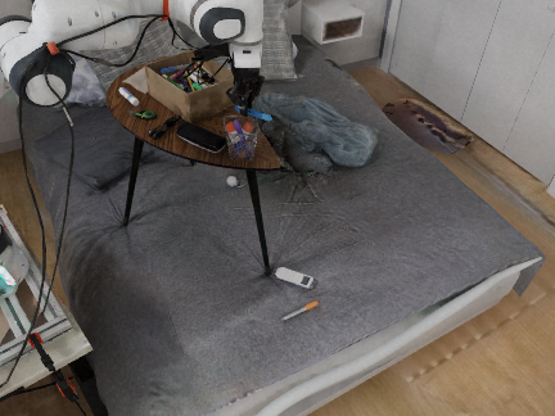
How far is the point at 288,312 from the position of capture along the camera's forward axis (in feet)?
5.361

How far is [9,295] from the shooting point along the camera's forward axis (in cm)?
127.2

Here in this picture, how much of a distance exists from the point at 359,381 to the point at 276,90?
1544 mm

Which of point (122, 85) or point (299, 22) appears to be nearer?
point (122, 85)

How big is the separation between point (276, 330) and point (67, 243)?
0.928m

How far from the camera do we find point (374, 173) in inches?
83.63

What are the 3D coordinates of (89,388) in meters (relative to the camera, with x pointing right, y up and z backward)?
(-0.665, -0.645, -1.763)

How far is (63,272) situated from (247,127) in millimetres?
1044

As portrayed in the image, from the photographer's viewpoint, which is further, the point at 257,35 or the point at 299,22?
the point at 299,22

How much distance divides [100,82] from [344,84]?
123.7cm

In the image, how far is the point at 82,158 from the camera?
212.1 centimetres

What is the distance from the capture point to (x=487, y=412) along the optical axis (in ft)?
5.904

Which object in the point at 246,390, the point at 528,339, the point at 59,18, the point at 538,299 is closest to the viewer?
the point at 59,18

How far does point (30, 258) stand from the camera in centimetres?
136.0

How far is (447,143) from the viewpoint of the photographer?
2986mm

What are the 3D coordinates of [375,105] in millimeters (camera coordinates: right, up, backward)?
(531, 545, -2568)

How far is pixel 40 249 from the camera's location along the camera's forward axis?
2.408 metres
